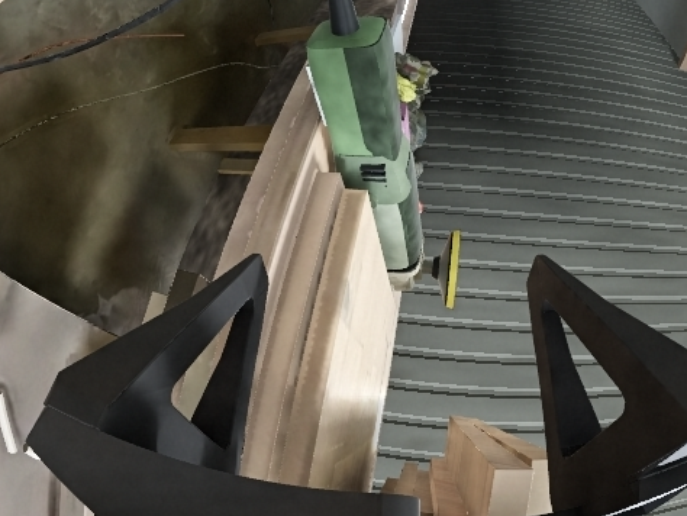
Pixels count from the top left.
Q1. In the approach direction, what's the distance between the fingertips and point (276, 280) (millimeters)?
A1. Around 54 millimeters to go.

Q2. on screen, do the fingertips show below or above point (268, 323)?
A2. In the picture, the fingertips are above point (268, 323).

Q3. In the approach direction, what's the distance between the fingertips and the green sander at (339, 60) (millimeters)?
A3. Around 123 millimeters to go.

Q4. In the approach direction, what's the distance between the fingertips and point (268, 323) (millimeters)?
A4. Around 33 millimeters to go.

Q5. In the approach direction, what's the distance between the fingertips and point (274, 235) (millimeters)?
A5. Around 68 millimeters to go.

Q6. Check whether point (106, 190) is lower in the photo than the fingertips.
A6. No.

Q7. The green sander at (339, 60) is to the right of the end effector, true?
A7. No.

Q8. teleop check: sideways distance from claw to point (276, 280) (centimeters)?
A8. Probably 6.9 centimeters to the left.

